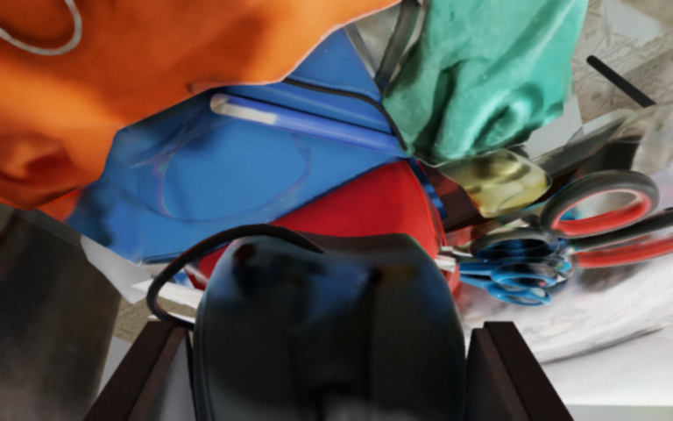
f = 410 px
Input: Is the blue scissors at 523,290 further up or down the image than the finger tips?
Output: up
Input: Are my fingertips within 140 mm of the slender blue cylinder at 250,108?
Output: nope
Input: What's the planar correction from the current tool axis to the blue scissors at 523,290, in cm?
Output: right 11.0 cm, down 6.7 cm
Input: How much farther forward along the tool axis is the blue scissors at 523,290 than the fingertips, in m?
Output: 0.118 m
